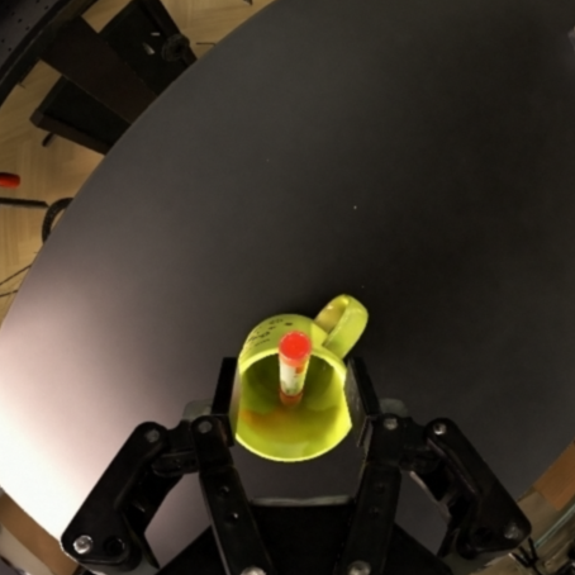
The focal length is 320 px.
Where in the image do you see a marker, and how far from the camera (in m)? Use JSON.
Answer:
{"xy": [291, 386], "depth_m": 0.203}

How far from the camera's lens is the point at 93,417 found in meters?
0.299

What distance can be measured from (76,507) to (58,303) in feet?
1.037

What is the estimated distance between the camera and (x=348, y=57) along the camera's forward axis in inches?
9.82

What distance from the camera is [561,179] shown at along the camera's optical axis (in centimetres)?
26.3

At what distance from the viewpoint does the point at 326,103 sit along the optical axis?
257mm

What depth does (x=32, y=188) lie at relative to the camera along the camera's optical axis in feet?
3.163

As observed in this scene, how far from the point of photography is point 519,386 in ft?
0.973

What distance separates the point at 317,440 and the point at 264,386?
0.081m

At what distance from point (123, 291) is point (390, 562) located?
293mm

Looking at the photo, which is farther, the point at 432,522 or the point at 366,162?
the point at 432,522

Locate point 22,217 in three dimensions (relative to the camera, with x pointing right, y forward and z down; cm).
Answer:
(-107.9, 97.9, -27.9)

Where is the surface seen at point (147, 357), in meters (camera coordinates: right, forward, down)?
(-0.135, 0.289, 0.069)

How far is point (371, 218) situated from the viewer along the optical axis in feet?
0.890

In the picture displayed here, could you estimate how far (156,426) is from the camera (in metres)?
0.102

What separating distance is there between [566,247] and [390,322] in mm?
242

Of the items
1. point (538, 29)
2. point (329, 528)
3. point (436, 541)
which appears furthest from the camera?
point (436, 541)

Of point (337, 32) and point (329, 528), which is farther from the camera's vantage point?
point (337, 32)
